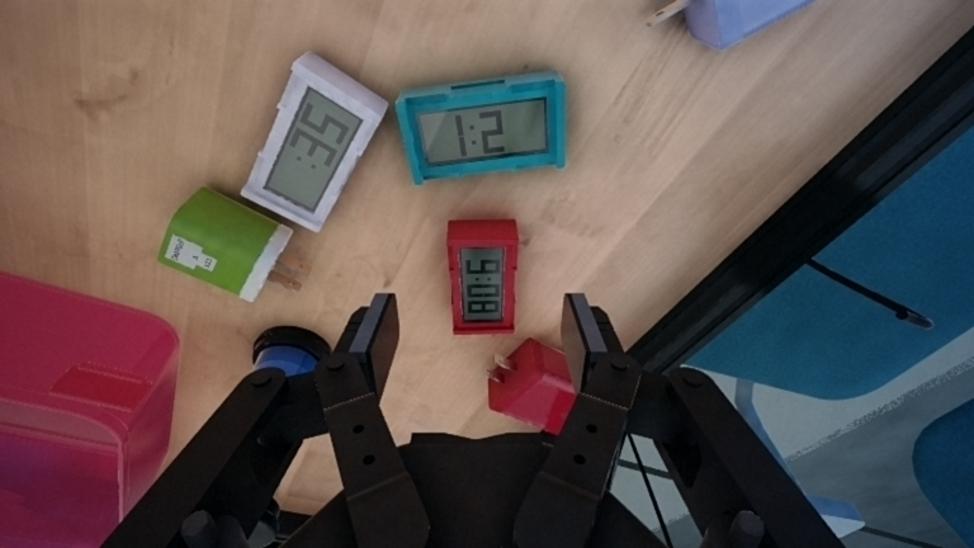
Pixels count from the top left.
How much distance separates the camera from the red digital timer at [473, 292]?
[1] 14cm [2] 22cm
[2]

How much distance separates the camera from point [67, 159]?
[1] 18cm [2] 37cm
[1]

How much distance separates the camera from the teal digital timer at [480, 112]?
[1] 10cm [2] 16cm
[2]

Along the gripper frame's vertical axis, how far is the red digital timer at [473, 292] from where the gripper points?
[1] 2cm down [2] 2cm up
[1]

